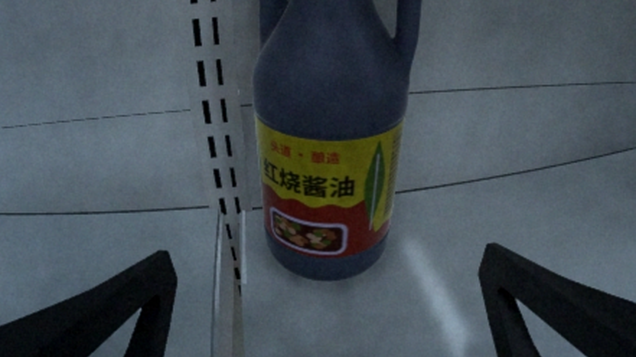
Check the distance from my fingertips to the dark jug at pixel (307, 146).
=> roughly 77mm
Horizontal and vertical move so the jaws point at the surface at (193, 311)?
=> 78mm left, then 97mm down
Straight-line distance, gripper fingertips to the surface at (97, 143)?
=> roughly 217mm
